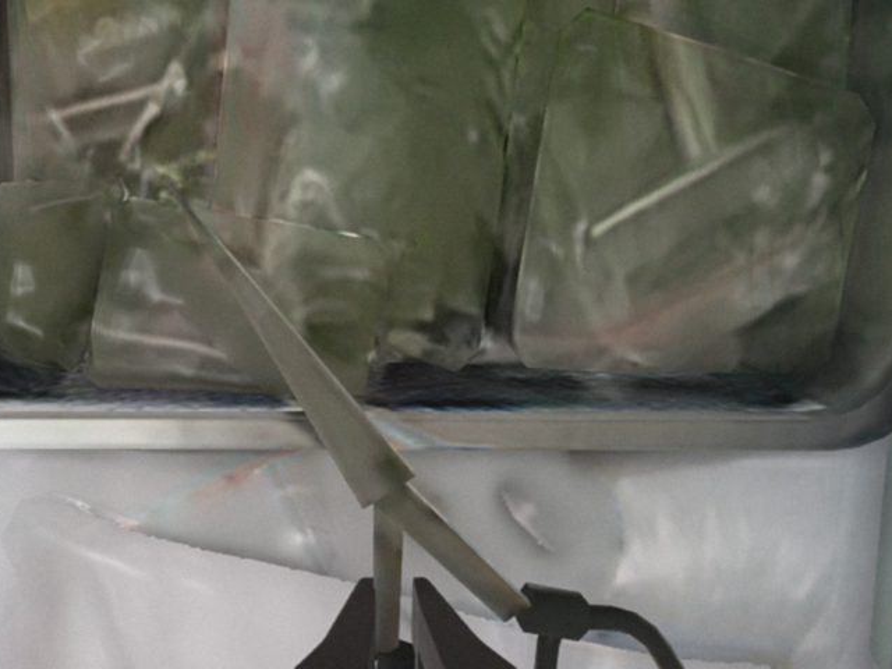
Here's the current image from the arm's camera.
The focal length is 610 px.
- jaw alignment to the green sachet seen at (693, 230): Right by 8.6 centimetres, up by 7.2 centimetres.
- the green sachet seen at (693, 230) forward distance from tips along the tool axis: 6.3 centimetres.
